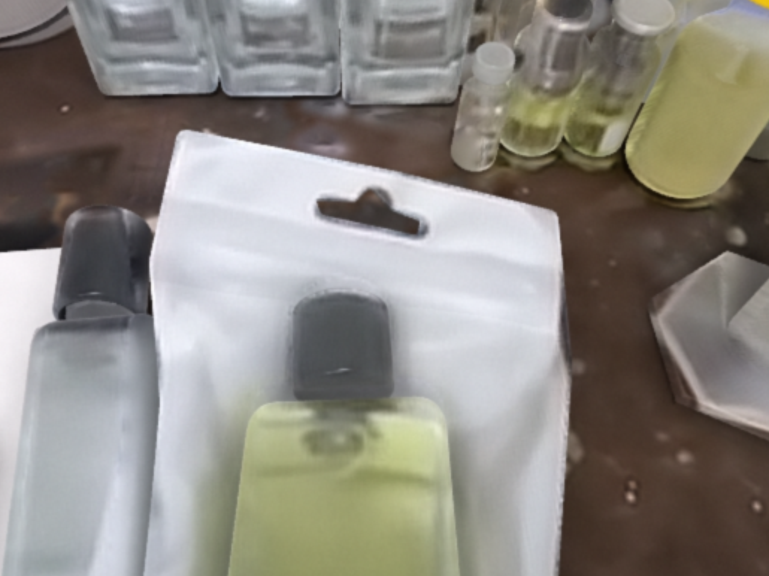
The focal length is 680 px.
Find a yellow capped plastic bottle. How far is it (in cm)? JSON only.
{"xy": [674, 127], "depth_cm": 17.5}
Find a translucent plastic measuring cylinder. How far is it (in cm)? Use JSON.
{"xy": [729, 324], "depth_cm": 16.7}
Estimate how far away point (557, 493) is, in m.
0.124
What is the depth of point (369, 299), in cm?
12.2
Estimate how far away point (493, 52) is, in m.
0.168
